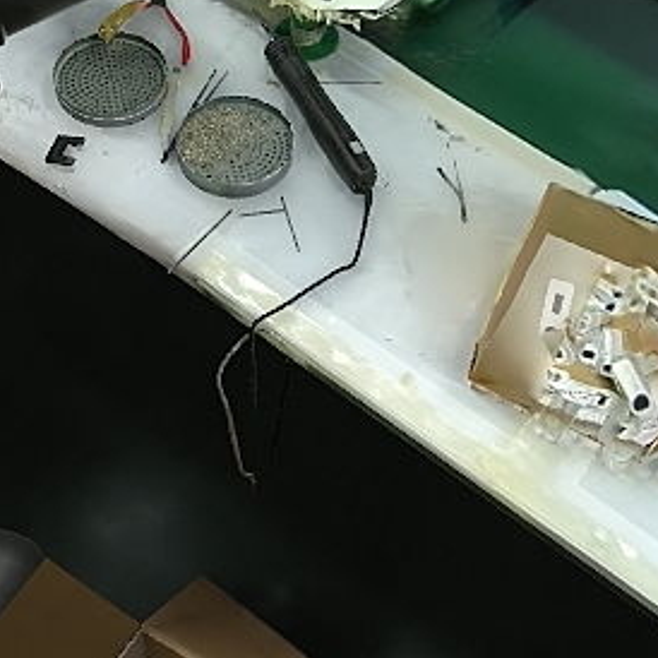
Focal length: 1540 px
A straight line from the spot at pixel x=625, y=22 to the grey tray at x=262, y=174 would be 0.46 m long.
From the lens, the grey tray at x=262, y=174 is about 1.49 m away.
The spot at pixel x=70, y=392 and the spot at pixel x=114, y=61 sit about 0.75 m from each other.
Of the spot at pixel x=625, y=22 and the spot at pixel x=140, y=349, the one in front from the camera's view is the spot at pixel x=625, y=22.
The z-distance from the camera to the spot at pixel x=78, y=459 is 2.14 m.
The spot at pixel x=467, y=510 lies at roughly 2.13 m from the camera.
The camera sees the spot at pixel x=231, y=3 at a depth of 1.63 m.
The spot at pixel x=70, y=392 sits 2.20 m from the camera.
